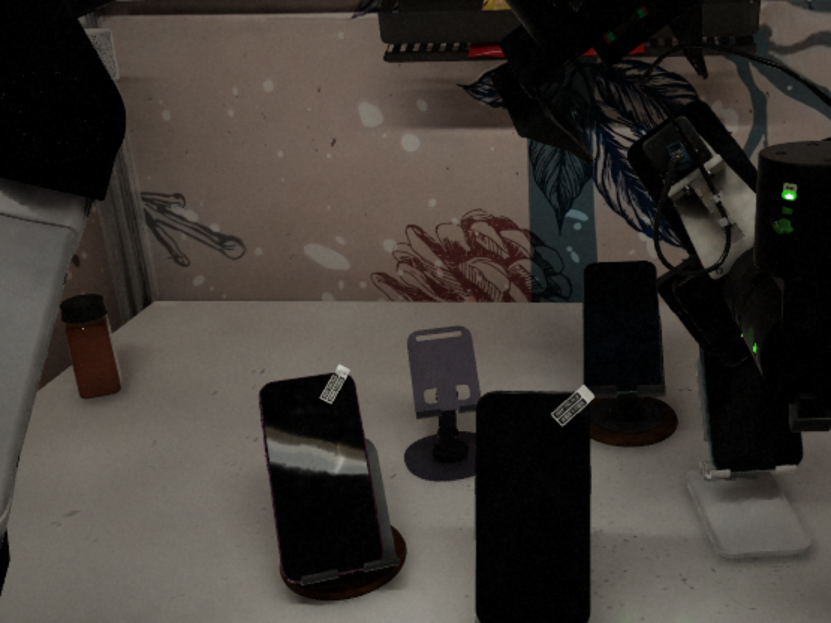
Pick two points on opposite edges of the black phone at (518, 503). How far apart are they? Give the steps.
True size ≈ 7.1 cm
Edge pixels: (476, 503), (591, 503)
Size in the image = 591 - 476 = 115 px
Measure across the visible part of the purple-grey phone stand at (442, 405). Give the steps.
True size ≈ 13.7 cm
Edge pixels: (440, 481), (445, 326)
Size in the image = √((445 - 440)² + (481 - 326)²) = 155 px
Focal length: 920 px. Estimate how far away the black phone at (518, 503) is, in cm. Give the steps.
Distance from the camera = focal length × true size / size in the image = 920 × 7.1 / 115 = 56.8 cm
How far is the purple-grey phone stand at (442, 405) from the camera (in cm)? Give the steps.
Distance from the camera = focal length × true size / size in the image = 920 × 13.7 / 155 = 81.3 cm
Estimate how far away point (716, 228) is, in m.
0.550
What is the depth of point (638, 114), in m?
1.136
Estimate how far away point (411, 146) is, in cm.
118.4
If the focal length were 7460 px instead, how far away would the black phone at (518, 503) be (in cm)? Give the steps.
Distance from the camera = focal length × true size / size in the image = 7460 × 7.1 / 115 = 460.6 cm
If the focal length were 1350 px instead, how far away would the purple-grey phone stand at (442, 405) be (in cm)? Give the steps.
Distance from the camera = focal length × true size / size in the image = 1350 × 13.7 / 155 = 119.3 cm
